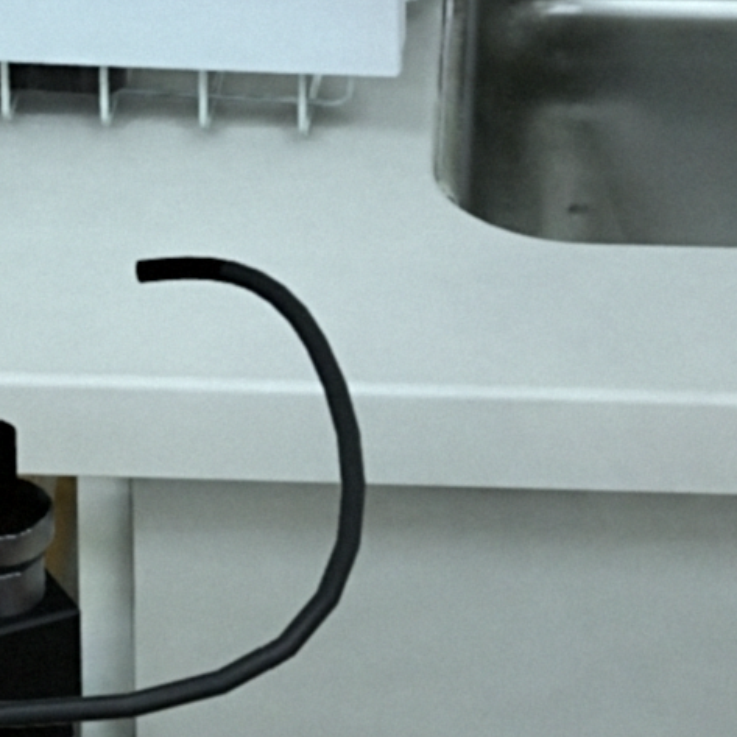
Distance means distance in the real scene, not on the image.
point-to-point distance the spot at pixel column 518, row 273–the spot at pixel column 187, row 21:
0.15 metres.
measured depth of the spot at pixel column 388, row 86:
2.12 metres.
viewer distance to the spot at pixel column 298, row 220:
2.04 metres.
